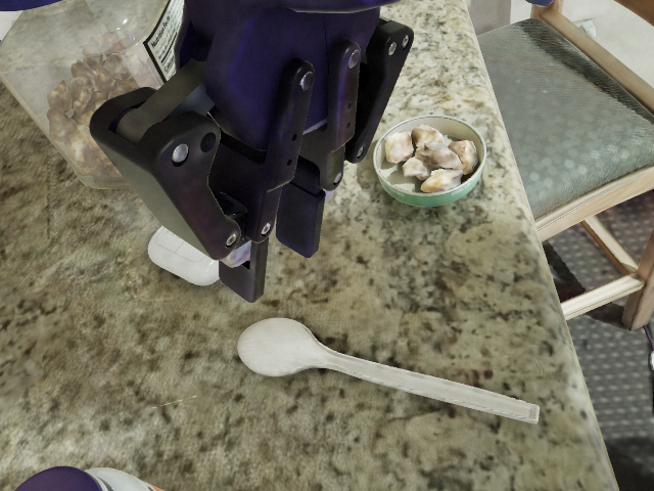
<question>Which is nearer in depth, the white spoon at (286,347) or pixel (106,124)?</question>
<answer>pixel (106,124)</answer>
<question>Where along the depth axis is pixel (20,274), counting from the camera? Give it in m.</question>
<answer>0.387 m</answer>
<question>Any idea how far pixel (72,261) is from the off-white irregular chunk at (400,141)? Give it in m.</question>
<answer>0.249 m</answer>
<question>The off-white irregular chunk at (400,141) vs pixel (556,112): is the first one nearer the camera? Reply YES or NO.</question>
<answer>YES</answer>
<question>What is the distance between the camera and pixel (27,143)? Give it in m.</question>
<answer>0.479 m</answer>
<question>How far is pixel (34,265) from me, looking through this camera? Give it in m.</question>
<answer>0.390 m</answer>
